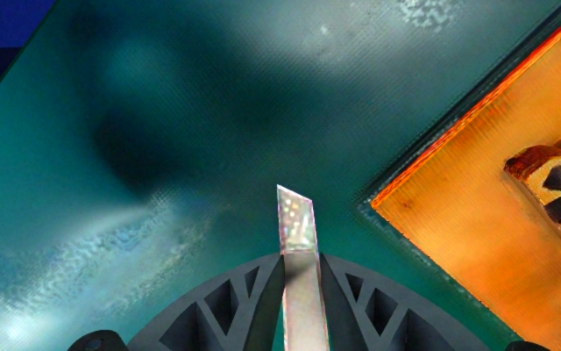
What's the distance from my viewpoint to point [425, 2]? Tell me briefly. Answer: It's about 17.1 centimetres away.
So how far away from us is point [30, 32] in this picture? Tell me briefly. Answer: Maybe 88.8 centimetres.
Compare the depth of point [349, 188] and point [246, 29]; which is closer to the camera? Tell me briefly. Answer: Closer: point [246, 29]
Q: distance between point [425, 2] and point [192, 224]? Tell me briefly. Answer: The distance is about 17.6 centimetres.
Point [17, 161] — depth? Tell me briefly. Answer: Its depth is about 21.2 centimetres.
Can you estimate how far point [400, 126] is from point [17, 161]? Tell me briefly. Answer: I'd say 22.3 centimetres.
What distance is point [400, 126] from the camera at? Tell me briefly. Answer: Roughly 19.4 centimetres from the viewpoint.
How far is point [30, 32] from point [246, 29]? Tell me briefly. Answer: 97.5 centimetres or so.
